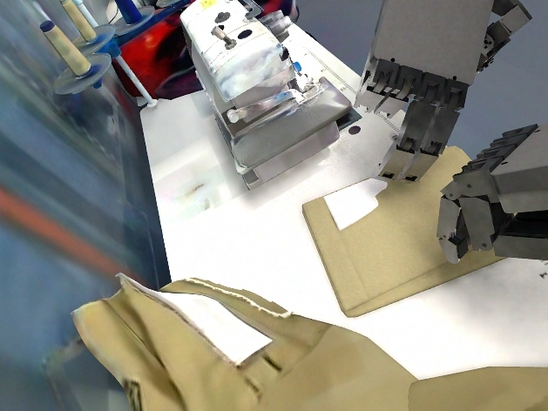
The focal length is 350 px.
the spot at pixel (x=503, y=2) z-depth:
41.1cm
depth to the thread stand at (x=75, y=84):
66.7cm
the tan thread spool at (x=52, y=31) camera distance:
60.6cm
the spot at pixel (x=233, y=338) z-depth:
45.7cm
real distance the tan thread spool at (x=52, y=31) to the thread stand at (x=75, y=84):
9.4cm
